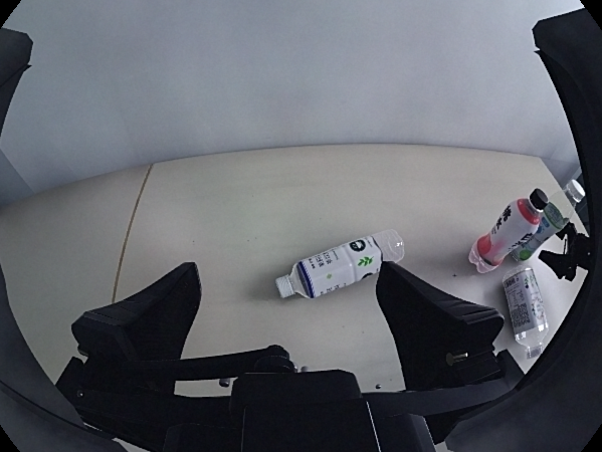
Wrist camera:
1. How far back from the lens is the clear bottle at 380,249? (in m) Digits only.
0.362
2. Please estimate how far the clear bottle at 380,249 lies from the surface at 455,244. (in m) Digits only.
0.207
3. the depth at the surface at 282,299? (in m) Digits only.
0.383
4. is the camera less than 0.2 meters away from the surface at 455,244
No.
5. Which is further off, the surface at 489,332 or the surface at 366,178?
surface at 366,178
